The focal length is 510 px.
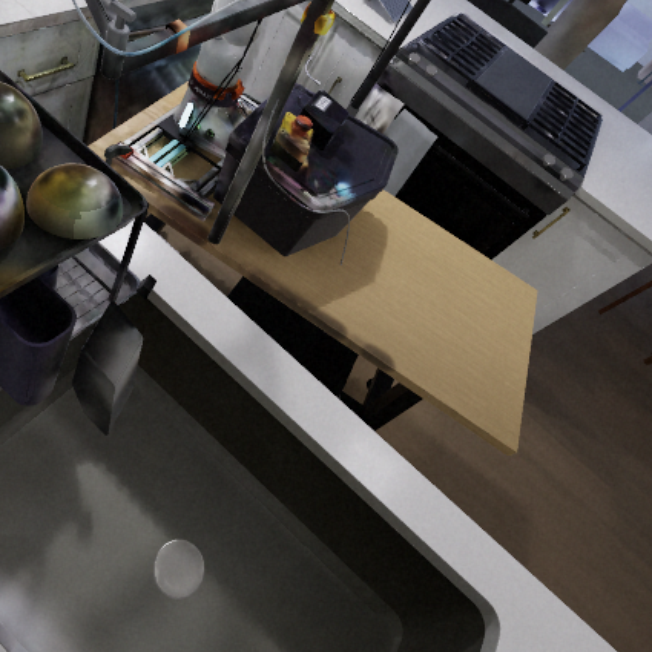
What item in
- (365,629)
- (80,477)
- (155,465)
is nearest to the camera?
(80,477)

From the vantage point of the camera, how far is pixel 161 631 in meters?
0.80

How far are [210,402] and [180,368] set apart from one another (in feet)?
0.27

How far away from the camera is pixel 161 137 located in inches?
48.93

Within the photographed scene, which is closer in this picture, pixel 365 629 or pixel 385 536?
pixel 385 536

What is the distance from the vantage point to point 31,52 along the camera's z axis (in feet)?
3.50

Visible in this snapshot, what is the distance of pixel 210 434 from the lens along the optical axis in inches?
38.50

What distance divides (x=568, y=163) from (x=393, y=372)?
3.839ft

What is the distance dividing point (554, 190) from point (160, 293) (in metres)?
1.50

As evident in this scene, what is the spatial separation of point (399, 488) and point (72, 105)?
1313mm

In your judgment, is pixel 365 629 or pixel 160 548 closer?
pixel 160 548

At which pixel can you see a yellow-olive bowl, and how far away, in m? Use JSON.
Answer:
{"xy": [82, 209], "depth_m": 0.483}

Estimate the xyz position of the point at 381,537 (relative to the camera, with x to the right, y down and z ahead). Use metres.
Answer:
(0.078, 0.341, 0.889)

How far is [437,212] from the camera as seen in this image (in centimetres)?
205.1

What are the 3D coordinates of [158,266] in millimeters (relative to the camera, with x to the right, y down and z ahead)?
(-289, -103, 829)

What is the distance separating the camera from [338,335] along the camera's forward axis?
3.937 feet

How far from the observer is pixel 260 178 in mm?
1111

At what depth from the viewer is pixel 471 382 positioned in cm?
130.9
